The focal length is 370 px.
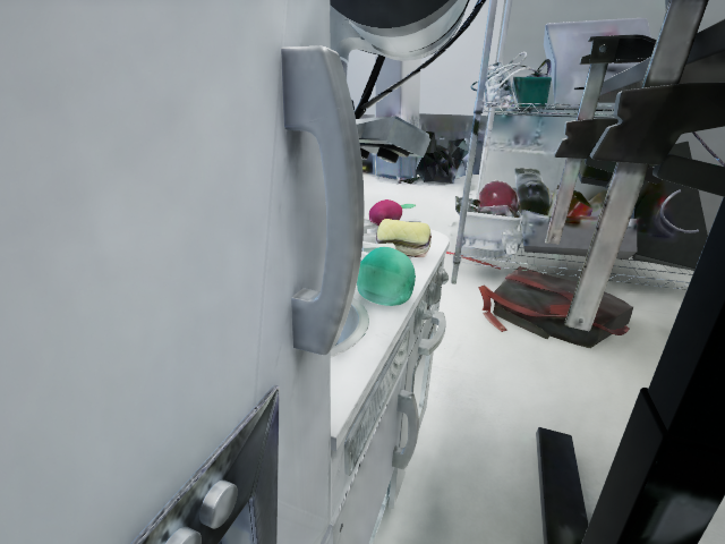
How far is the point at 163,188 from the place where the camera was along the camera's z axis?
0.095 m

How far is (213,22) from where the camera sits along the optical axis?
10.1 centimetres

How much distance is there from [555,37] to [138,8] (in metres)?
1.576

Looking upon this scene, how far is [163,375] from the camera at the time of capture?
0.345 ft

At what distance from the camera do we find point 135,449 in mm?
100

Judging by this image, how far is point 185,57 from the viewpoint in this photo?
9.5 cm

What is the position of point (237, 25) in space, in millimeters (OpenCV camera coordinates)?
(-37, -72, 110)

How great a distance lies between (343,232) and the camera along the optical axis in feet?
0.481

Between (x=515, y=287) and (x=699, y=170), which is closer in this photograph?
(x=699, y=170)

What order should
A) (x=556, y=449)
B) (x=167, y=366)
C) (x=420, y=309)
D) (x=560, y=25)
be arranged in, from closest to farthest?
(x=167, y=366), (x=420, y=309), (x=556, y=449), (x=560, y=25)

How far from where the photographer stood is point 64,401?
80 mm

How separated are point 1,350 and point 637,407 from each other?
486 millimetres

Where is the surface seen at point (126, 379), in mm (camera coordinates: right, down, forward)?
(-59, 27, 94)

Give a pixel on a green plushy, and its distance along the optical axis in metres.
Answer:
(394, 275), 0.410 metres

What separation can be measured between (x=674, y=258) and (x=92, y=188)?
1.839 meters

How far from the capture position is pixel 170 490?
115 millimetres

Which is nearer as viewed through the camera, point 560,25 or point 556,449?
point 556,449

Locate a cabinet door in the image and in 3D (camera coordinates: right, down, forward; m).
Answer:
(374, 475), at (0.013, 0.224, 0.411)

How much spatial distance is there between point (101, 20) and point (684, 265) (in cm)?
186.5
